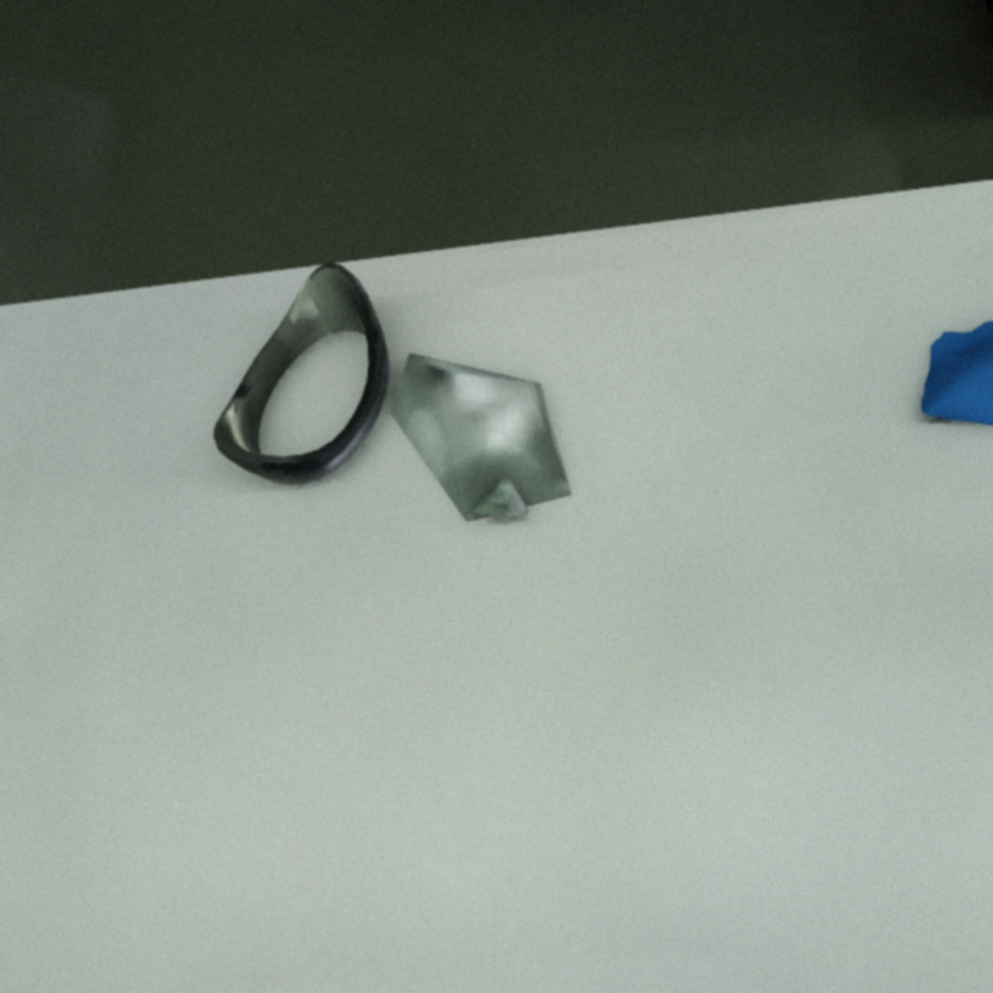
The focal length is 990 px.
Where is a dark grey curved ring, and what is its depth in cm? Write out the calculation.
Location: (339, 311)
Opposite edges: (259, 476), (372, 304)
Span in pixels = √((372 - 259)² + (476 - 304)²) = 206 px
True span ≈ 16.3 cm
Distance from the camera = focal length · true span / span in pixels = 990 · 16.3 / 206 = 78.3 cm
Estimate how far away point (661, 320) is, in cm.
82.8
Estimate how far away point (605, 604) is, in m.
0.761
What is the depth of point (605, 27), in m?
1.847
